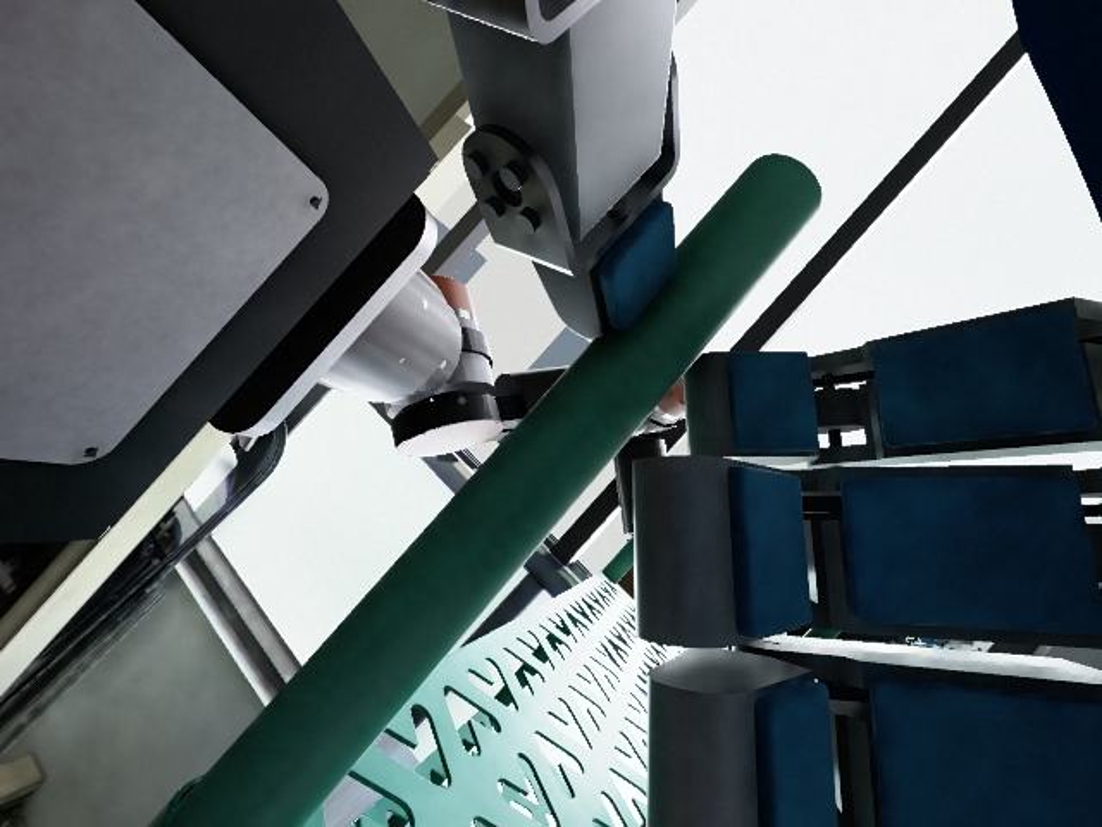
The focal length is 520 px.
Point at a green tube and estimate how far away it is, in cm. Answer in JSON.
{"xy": [267, 760], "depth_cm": 8.6}
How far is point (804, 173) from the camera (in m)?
0.120
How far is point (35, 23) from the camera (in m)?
0.142
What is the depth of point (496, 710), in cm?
19.1
